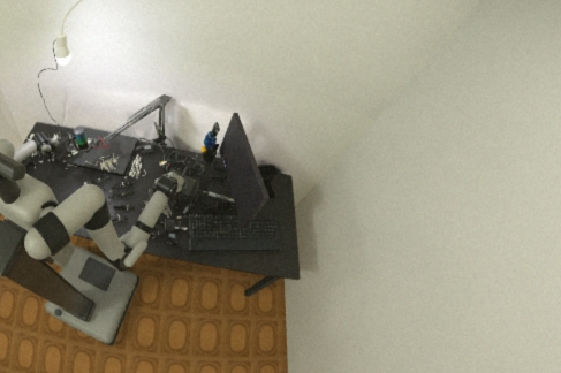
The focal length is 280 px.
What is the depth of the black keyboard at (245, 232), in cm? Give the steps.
True size ≈ 44.4 cm
Edge pixels: (189, 232), (278, 232)
Size in the image = 278 − 189 = 89 px
Depth = focal length × true size ÷ size in the image = 280 × 44.4 ÷ 89 = 139.7 cm
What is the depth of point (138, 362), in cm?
151.3
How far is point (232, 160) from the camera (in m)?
1.251
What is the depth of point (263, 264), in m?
1.342
